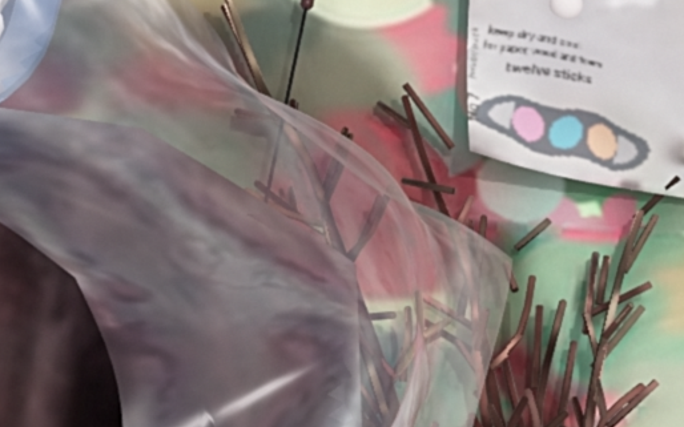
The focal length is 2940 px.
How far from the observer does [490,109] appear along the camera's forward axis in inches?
33.25

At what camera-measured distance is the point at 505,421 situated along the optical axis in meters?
0.80

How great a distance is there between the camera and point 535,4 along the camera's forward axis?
0.87m

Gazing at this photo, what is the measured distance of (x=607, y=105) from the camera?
0.85 m

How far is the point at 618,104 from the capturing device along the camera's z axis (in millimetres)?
851

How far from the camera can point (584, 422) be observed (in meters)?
0.80

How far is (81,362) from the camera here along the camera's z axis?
684mm

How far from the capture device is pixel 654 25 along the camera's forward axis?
86.8 cm

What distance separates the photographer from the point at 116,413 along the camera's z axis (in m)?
0.68
